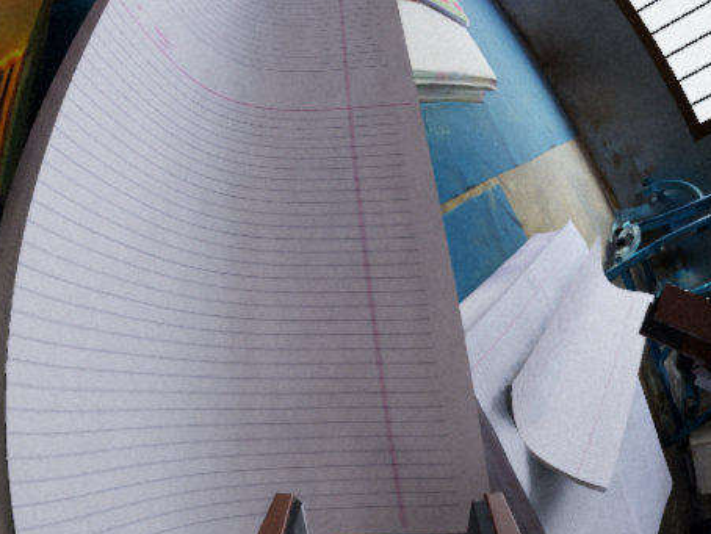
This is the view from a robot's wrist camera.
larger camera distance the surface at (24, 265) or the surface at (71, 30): the surface at (71, 30)
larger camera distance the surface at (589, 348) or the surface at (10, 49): the surface at (589, 348)
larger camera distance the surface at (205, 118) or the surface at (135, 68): the surface at (205, 118)
